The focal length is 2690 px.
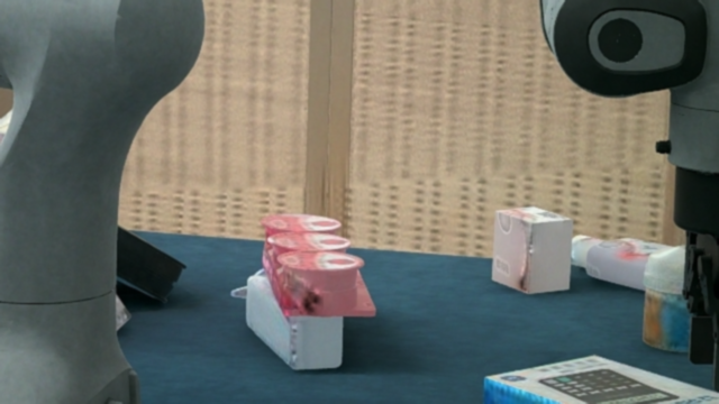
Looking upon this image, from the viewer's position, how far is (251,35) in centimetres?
342.4

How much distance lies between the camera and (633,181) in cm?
322.9

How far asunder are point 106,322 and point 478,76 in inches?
58.48

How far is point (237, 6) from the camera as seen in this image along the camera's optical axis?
3424 millimetres

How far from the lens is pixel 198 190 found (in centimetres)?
349.4

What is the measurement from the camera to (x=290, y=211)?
344.5cm

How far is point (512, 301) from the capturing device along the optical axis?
2475 mm

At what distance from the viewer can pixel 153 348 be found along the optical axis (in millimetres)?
2277

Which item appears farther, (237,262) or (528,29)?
(528,29)

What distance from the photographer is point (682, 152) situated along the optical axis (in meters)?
1.993

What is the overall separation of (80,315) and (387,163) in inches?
61.12

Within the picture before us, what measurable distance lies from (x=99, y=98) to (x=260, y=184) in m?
1.679

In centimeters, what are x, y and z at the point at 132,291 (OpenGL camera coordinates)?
(-20.9, -8.2, -247.4)

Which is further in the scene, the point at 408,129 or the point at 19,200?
the point at 408,129

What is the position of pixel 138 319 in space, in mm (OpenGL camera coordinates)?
(-195, -103, -2373)

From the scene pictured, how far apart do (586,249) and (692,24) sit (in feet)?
2.167

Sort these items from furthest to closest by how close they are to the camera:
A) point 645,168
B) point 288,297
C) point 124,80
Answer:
point 645,168
point 288,297
point 124,80
